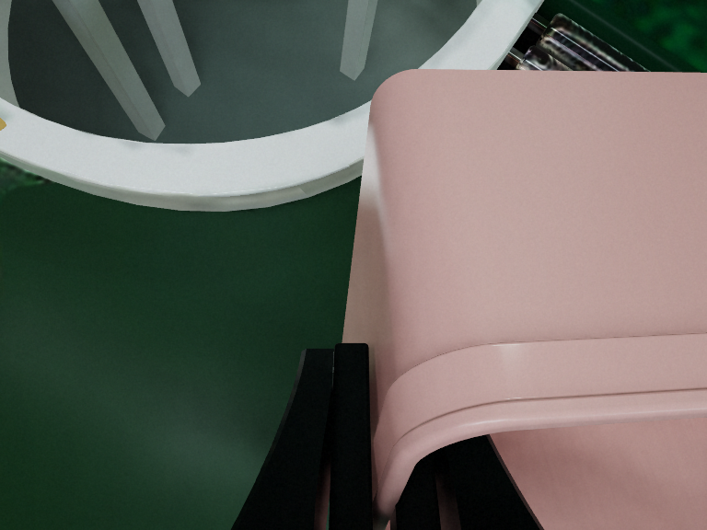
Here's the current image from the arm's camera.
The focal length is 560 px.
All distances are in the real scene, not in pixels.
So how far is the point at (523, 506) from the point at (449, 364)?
3.0 centimetres

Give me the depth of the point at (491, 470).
9.5 centimetres

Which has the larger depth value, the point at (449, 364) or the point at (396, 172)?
the point at (396, 172)

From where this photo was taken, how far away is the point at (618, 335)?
8.6 centimetres

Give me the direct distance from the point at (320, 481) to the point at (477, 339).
4.0 centimetres

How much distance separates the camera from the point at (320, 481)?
9.9 centimetres

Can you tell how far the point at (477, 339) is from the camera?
8.3 centimetres

